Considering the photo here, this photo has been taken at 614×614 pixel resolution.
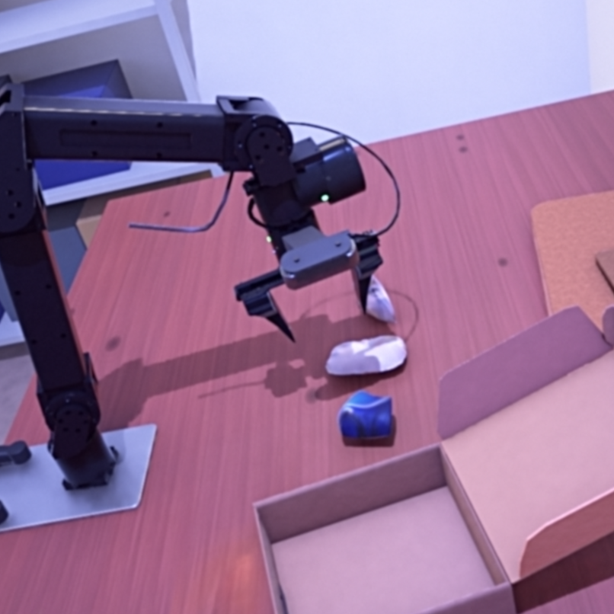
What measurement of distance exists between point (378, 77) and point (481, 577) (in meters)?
2.01

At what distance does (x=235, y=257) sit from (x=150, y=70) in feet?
4.46

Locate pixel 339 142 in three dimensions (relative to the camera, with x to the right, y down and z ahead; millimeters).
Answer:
(34, -171, 896)

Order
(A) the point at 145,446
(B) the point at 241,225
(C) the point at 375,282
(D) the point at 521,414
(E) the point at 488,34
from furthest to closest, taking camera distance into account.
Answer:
(E) the point at 488,34, (B) the point at 241,225, (C) the point at 375,282, (A) the point at 145,446, (D) the point at 521,414

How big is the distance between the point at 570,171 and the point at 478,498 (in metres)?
0.75

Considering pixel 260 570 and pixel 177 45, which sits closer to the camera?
pixel 260 570

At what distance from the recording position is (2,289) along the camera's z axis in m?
2.67

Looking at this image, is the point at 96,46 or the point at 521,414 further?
the point at 96,46

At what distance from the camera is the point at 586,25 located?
2473mm

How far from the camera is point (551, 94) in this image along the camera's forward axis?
2.59 metres

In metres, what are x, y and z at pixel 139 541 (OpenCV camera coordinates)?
(-0.181, 0.254, 0.934)

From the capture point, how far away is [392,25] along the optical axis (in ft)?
8.14

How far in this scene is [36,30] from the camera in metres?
2.18

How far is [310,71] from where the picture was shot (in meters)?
2.56

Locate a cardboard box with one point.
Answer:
(417, 596)

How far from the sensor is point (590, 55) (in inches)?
98.38

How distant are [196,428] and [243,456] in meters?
0.09

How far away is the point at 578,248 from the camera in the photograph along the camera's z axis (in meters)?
1.14
